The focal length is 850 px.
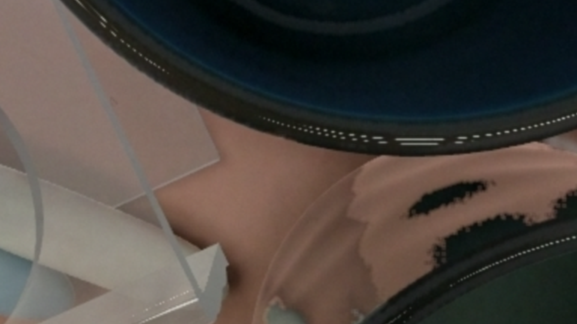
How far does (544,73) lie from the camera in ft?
0.307

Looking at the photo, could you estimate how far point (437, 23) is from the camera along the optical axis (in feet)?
0.515

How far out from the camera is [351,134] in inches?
3.15

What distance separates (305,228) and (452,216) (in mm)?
52

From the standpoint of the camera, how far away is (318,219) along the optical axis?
0.478 feet

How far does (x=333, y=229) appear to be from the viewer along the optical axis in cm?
13.0

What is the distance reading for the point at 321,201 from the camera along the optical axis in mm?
155

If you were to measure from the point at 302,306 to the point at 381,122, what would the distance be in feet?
0.126

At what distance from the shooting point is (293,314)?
112mm

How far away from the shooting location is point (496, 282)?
6.57 inches

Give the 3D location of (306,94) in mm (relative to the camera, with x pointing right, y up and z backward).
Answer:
(2, 7, -90)

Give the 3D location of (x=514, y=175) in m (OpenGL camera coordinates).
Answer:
(0.029, -0.002, -0.110)

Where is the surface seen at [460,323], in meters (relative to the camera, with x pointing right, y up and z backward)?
(0.034, -0.032, -0.168)

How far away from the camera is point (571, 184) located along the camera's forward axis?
9.8 centimetres

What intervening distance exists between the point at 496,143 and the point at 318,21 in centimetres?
8.2

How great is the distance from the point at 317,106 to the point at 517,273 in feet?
0.322
